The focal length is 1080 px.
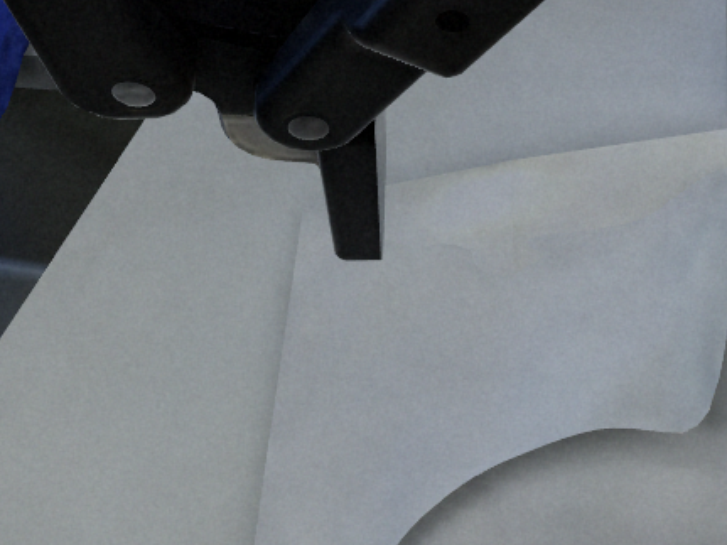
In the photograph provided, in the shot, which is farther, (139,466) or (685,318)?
(139,466)

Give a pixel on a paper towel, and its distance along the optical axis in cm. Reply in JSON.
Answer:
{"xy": [606, 343], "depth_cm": 28.3}

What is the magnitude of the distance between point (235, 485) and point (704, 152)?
0.169 metres

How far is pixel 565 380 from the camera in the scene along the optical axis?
0.279m

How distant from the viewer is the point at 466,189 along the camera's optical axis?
1.112 feet

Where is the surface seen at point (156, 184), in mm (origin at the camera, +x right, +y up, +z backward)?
(-74, 31, -389)

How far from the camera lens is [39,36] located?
0.351 feet

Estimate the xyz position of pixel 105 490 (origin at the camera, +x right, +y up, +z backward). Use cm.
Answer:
(-7.3, -6.2, -31.2)

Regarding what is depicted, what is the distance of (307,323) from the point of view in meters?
0.325

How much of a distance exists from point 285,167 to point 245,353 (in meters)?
0.077

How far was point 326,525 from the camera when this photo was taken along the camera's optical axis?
28.2 cm

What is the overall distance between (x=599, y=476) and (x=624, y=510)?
11 mm

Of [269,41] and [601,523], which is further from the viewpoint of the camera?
[601,523]

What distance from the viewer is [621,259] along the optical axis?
30.6 cm

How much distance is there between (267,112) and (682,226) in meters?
0.210

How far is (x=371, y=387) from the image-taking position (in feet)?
0.997

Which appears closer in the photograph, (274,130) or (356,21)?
(356,21)

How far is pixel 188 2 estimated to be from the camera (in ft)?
0.378
